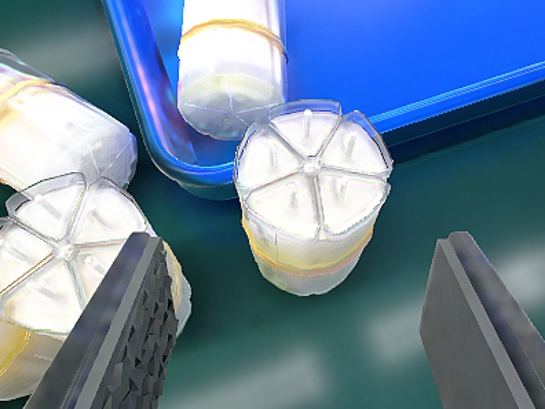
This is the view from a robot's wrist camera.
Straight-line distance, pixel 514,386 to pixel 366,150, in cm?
Just about 7.6 centimetres.

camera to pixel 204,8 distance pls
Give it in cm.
16.9 centimetres, roughly.

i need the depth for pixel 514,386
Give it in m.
It's roughly 0.059 metres from the lens.

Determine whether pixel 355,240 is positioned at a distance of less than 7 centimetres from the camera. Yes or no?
no

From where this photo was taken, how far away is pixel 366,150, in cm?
I'd estimate 12.5 centimetres.

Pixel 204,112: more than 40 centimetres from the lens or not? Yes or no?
no

